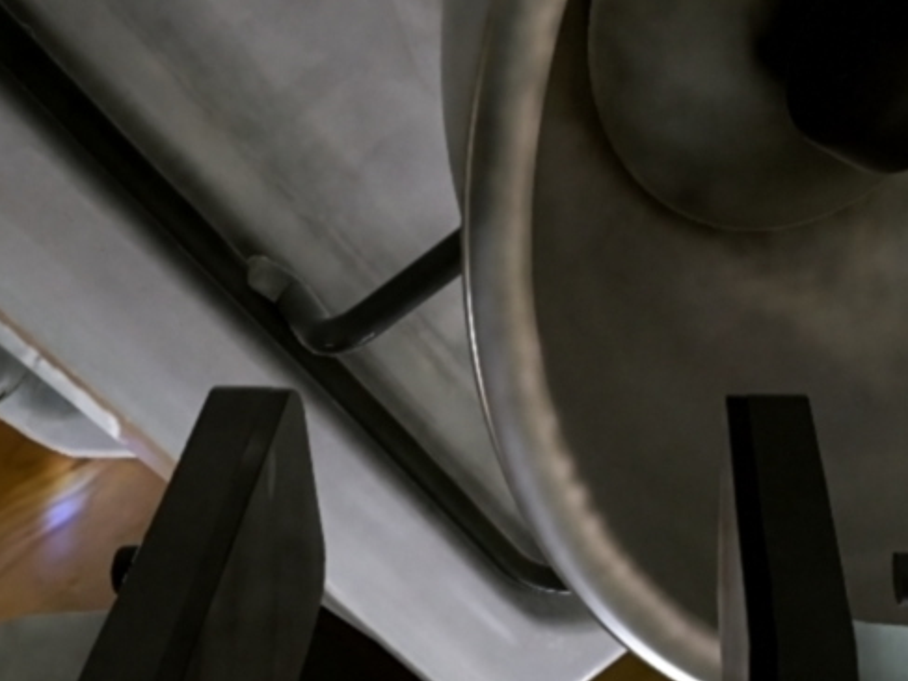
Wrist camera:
how far r the fingers from the surface at (x=529, y=402)
Round it.
1 inch
